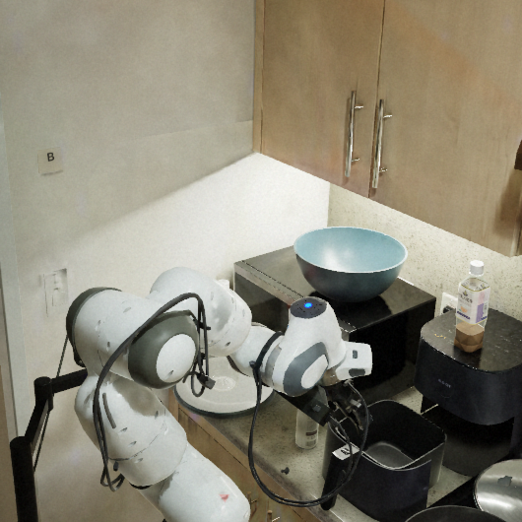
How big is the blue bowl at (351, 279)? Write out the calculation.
Actual size ≈ 26.1 cm
Opposite edges: (298, 264), (403, 264)
Size in pixels = 403 - 298 = 105 px
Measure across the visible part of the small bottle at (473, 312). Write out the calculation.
Actual size ≈ 6.9 cm
Opposite edges: (456, 310), (487, 314)
Size in pixels = √((487 - 456)² + (314 - 310)²) = 31 px
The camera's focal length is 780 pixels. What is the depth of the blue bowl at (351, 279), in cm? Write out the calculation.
Distance from the camera = focal length · actual size / size in pixels = 780 · 26.1 / 105 = 193.9 cm
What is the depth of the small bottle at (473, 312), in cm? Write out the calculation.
Distance from the camera = focal length · actual size / size in pixels = 780 · 6.9 / 31 = 173.6 cm
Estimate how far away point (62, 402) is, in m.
1.997
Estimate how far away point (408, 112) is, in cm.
167.5
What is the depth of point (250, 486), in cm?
198.1
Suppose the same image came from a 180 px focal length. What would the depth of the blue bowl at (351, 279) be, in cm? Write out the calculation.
Distance from the camera = focal length · actual size / size in pixels = 180 · 26.1 / 105 = 44.7 cm
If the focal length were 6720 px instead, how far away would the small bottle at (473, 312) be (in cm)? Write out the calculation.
Distance from the camera = focal length · actual size / size in pixels = 6720 · 6.9 / 31 = 1495.7 cm
